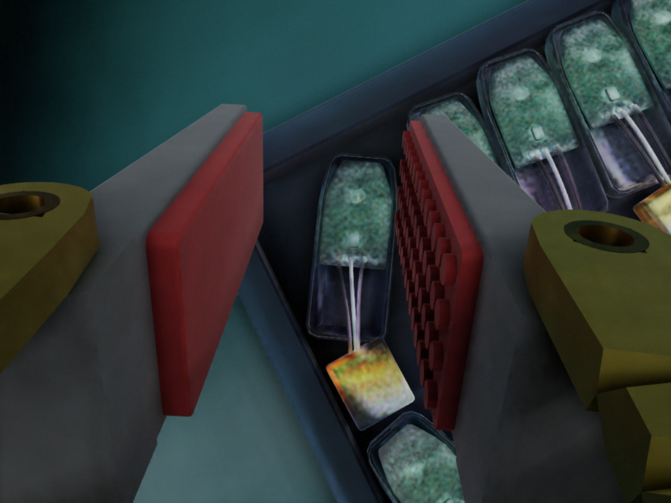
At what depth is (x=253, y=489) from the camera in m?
0.155

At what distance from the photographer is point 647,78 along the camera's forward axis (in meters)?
0.147

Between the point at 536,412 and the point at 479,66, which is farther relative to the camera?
the point at 479,66

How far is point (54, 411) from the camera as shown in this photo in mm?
45

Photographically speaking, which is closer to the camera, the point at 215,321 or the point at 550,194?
the point at 215,321

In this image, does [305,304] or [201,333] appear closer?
[201,333]

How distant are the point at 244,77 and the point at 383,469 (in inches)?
4.47

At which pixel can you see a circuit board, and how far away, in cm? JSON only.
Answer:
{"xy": [346, 207], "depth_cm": 14.4}

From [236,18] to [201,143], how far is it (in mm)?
107

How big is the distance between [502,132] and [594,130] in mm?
26

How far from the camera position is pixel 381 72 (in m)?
0.167

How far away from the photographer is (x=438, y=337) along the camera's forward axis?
0.208 ft

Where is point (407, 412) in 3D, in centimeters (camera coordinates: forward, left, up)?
(13.9, -1.7, -3.9)

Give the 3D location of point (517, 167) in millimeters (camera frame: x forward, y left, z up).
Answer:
(144, -45, 21)

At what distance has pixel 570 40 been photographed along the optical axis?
0.482 ft

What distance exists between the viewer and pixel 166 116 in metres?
0.169

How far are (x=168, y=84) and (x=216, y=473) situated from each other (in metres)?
0.110

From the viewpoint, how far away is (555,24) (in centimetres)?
15.0
